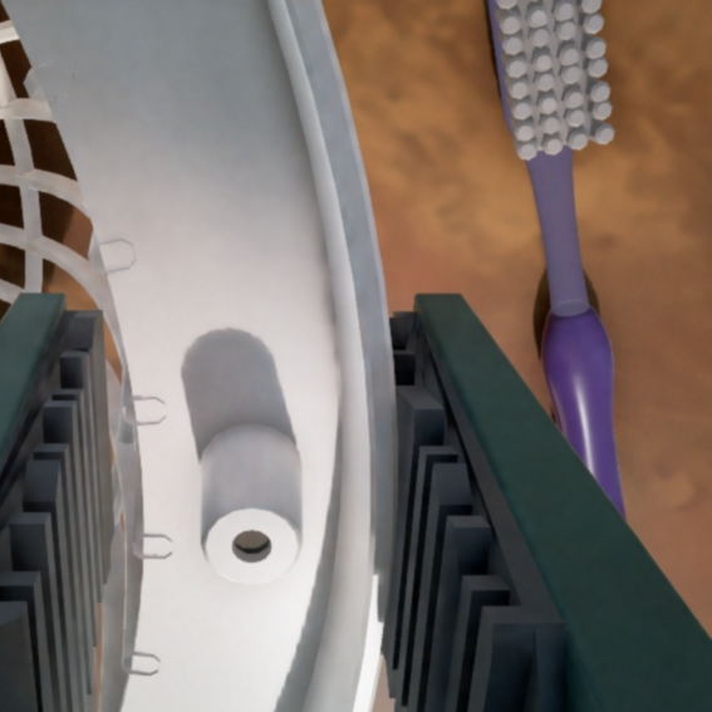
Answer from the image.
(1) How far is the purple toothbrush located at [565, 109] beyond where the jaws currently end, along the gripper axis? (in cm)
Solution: 6.7
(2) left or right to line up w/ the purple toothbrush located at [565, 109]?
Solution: right
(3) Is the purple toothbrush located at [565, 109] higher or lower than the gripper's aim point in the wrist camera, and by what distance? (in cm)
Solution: up: 1.4
